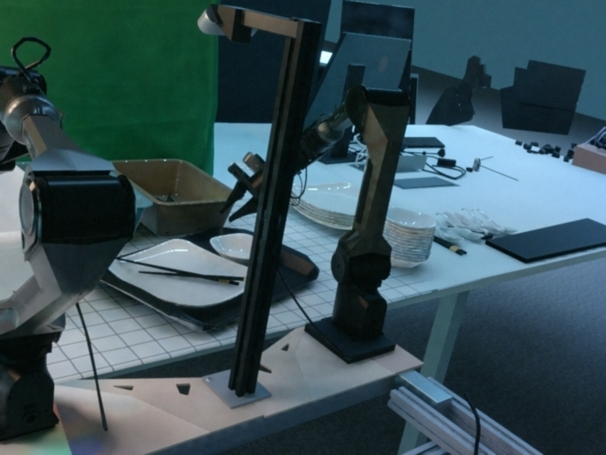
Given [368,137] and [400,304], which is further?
[400,304]

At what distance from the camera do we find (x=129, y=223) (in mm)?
677

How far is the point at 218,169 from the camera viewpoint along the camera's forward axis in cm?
211.2

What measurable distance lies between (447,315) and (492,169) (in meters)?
1.149

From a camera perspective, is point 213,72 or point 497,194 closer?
point 213,72

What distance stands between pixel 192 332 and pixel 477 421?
1.590 feet

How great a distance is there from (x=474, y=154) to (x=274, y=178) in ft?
7.437

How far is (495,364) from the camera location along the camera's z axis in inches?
112.51

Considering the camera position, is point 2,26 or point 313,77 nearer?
point 2,26

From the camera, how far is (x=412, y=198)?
2.204 m

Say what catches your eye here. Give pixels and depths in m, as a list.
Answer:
- flat black slab (551, 240): 1.996 m
- chopstick (239, 278): 1.333 m

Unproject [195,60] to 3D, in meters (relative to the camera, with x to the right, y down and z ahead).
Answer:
(-0.275, -0.426, 1.773)

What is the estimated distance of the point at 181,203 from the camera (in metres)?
1.494

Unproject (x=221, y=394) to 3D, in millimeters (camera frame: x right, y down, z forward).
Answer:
(-120, 246, 1022)

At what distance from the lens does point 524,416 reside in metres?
2.524

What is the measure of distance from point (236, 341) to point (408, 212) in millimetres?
776

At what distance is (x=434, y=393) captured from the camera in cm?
115.1

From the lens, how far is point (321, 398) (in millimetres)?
1071
